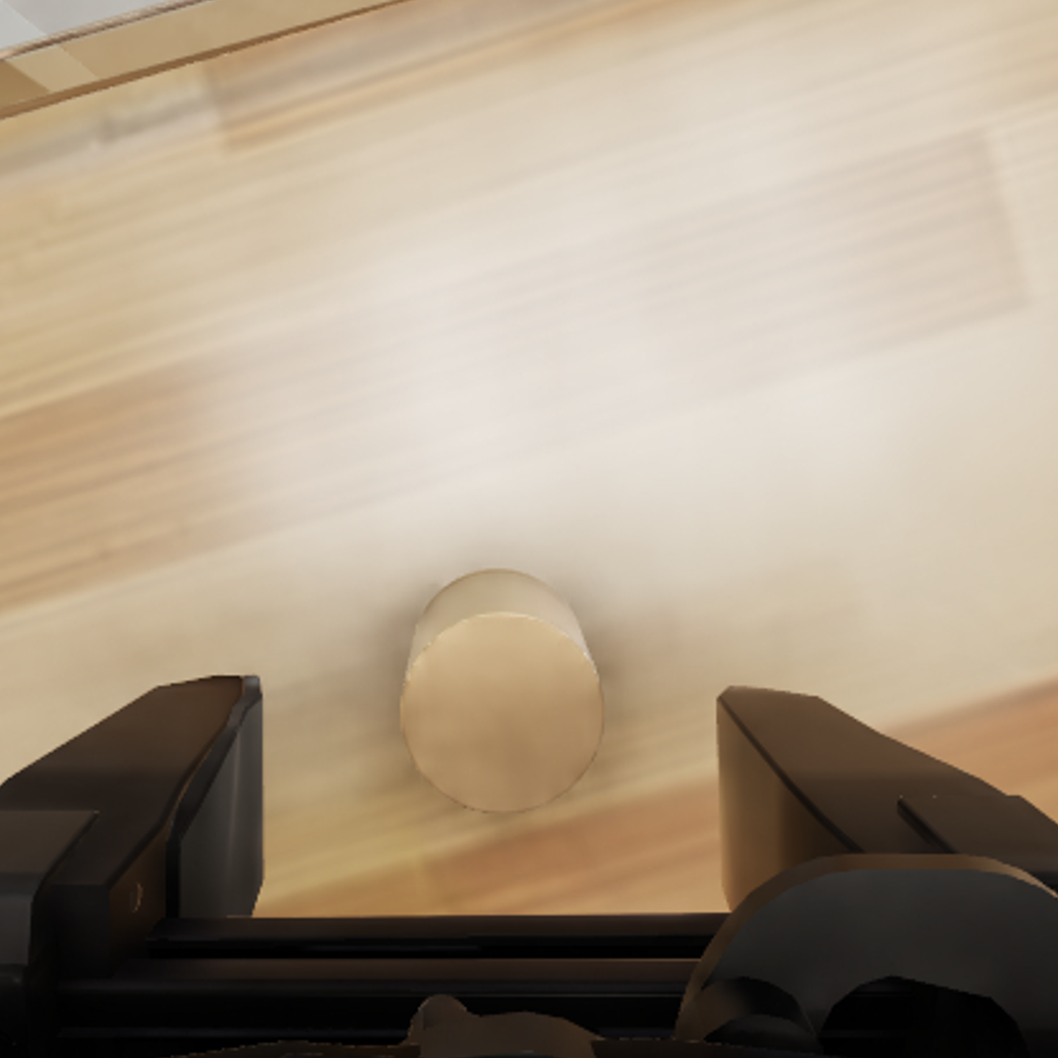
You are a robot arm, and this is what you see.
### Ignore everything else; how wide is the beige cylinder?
2.7 cm.

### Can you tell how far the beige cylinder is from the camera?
14.5 cm.

